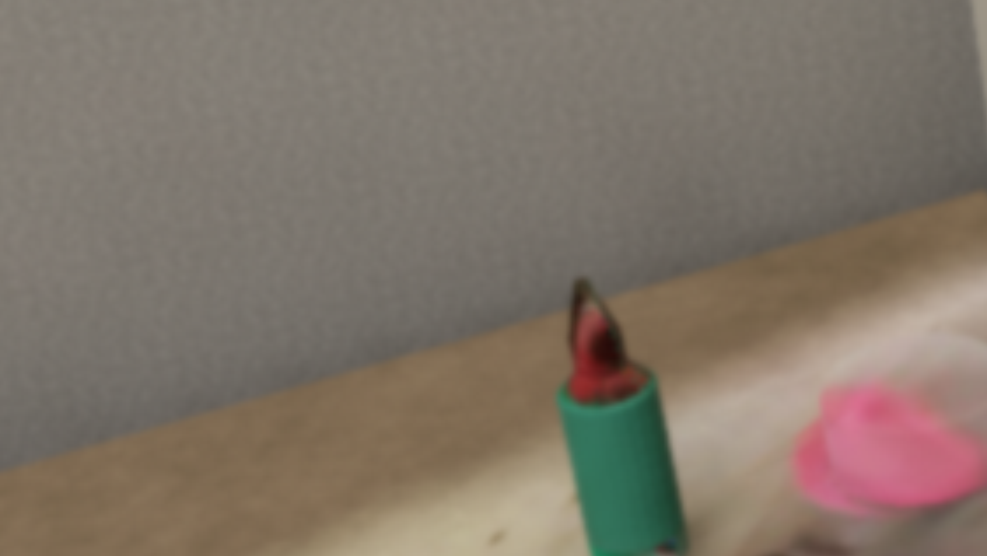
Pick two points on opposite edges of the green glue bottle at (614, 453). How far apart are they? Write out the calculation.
True span ≈ 4.1 cm
Edges: (570, 462), (667, 443)
Span in the image = √((667 - 570)² + (462 - 443)²) = 99 px
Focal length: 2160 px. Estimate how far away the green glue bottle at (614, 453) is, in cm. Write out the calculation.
Depth = focal length · true span / span in the image = 2160 · 4.1 / 99 = 89.5 cm
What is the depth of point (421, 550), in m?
0.978
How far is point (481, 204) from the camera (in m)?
1.186
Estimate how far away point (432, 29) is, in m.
1.143
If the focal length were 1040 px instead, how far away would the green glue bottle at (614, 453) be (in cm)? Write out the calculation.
Depth = focal length · true span / span in the image = 1040 · 4.1 / 99 = 43.1 cm
